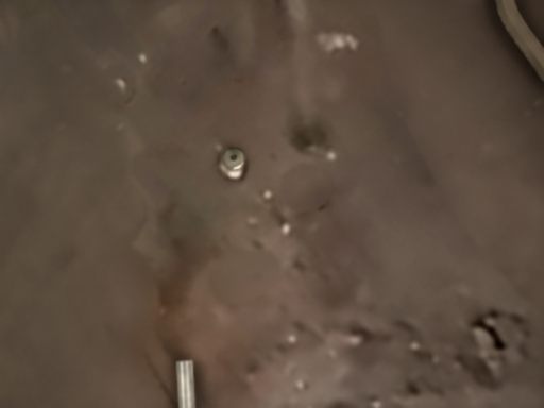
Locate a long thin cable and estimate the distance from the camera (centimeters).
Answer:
[531, 48], 30.2 centimeters

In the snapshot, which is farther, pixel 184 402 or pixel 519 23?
pixel 519 23

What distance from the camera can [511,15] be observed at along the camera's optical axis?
0.304 metres

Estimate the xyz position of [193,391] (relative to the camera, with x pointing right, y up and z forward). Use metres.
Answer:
(-0.043, -0.103, 0.278)

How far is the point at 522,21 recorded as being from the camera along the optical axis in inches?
11.96

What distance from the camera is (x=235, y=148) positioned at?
0.306 metres

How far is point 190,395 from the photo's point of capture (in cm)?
27.5

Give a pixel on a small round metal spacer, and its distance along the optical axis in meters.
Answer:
(239, 154), 0.305 meters

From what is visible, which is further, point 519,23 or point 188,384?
point 519,23

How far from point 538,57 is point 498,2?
0.041 meters

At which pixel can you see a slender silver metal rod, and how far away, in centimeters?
(186, 397), 27.4 centimeters

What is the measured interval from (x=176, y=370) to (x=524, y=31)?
282 mm

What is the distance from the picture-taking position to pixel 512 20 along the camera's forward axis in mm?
304

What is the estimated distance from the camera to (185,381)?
27.5cm

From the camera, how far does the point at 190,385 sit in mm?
276

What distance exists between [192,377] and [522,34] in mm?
276

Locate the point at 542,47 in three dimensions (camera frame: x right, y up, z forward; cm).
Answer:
(16.1, 9.3, 30.3)

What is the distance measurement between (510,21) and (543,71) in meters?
0.036

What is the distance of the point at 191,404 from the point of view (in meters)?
0.274
